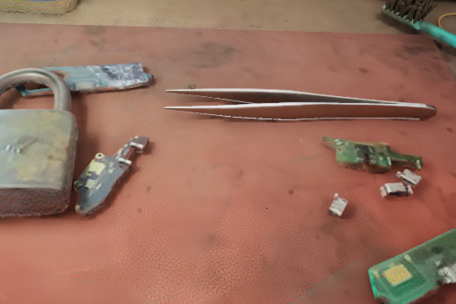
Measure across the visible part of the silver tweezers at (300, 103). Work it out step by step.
Physical span ≈ 1.2 cm
Edges: (300, 119), (301, 92)
Span in pixels = √((301 − 300)² + (119 − 92)²) = 27 px
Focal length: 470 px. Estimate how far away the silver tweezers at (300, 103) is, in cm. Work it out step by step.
Depth = focal length × physical span / span in pixels = 470 × 1.2 / 27 = 20.9 cm
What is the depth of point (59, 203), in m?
0.164
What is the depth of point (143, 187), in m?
0.180
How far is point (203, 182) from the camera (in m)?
0.182
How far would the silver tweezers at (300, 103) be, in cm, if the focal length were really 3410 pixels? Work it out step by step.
Depth = focal length × physical span / span in pixels = 3410 × 1.2 / 27 = 151.6 cm
